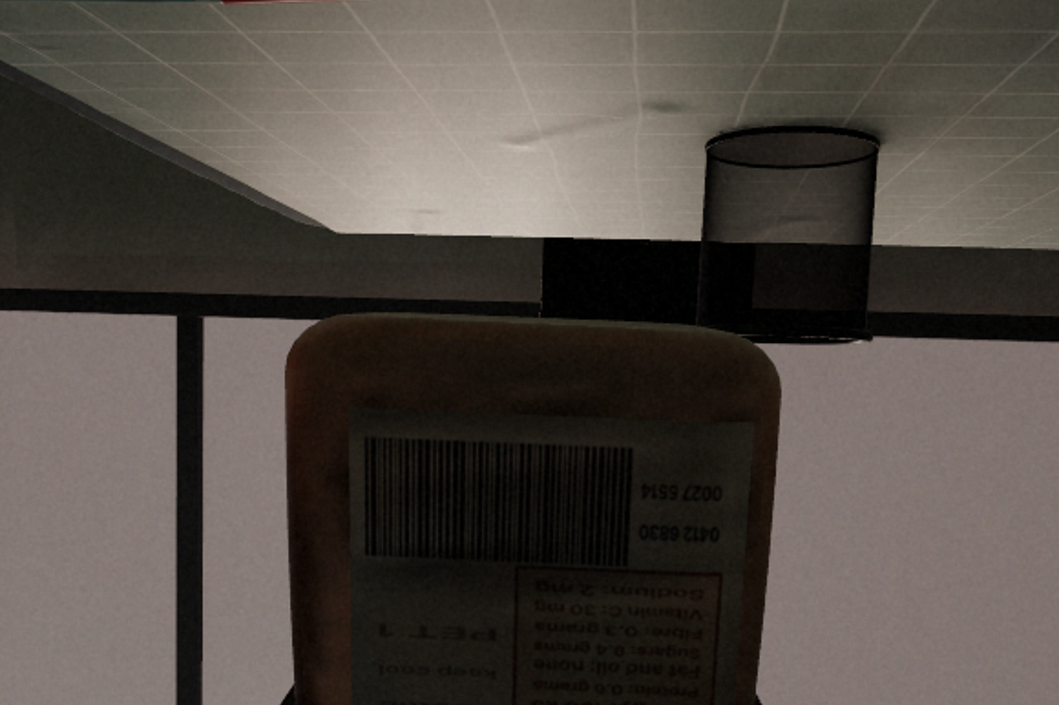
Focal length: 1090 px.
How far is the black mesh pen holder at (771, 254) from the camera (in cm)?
51.6
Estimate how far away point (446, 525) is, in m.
0.108
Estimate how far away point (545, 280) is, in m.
1.899
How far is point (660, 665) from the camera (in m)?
0.110
